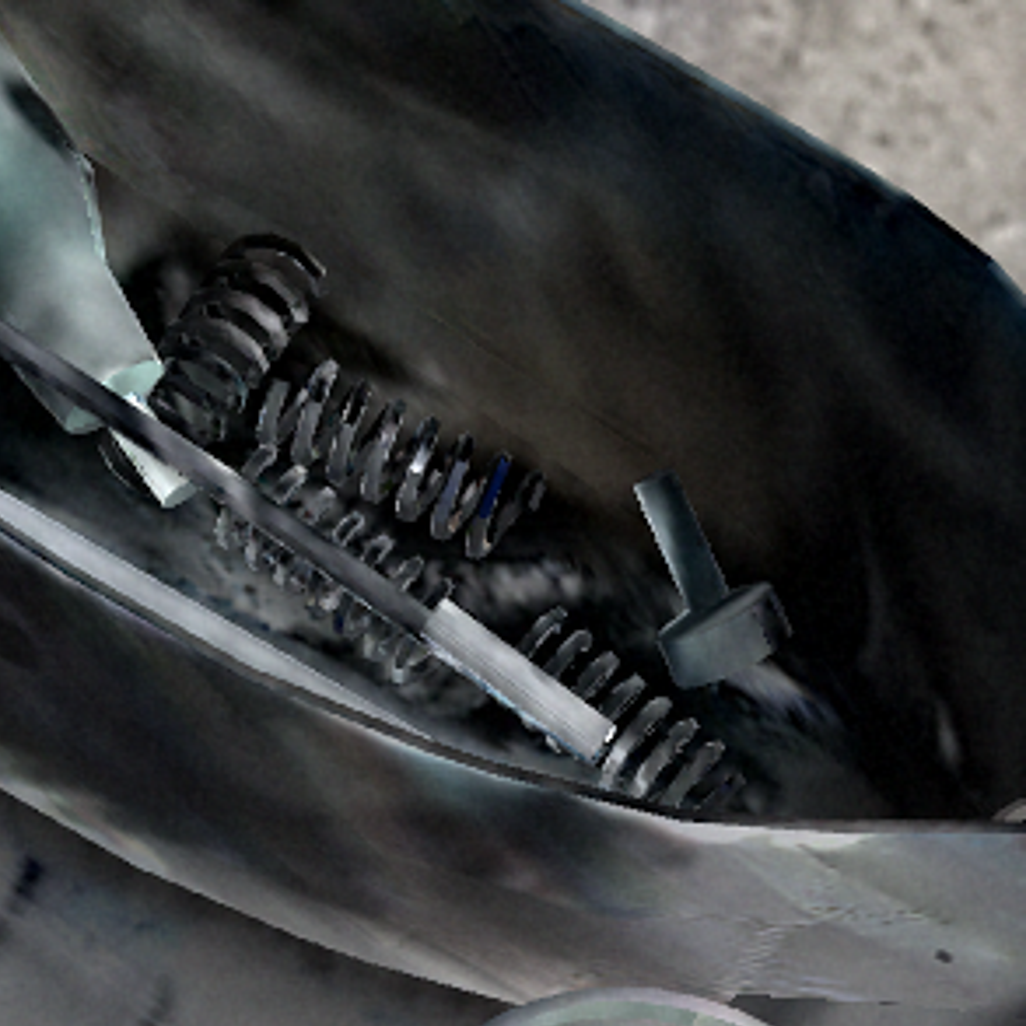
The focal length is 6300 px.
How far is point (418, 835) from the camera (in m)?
0.89
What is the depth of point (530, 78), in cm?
95.6
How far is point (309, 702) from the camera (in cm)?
87.0
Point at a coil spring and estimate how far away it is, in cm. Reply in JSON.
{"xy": [674, 737], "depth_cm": 95.3}
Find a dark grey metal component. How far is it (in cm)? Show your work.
Position in the image: (730, 639)
Edge pixels: (652, 473), (740, 672)
Apparent size = √((740 - 652)² + (672 - 473)²) = 218 px
Physical size ≈ 3.3 cm
Distance = focal length · physical size / apparent size = 6300 · 3.3 / 218 = 95.4 cm
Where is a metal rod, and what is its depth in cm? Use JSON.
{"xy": [460, 632], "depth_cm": 94.8}
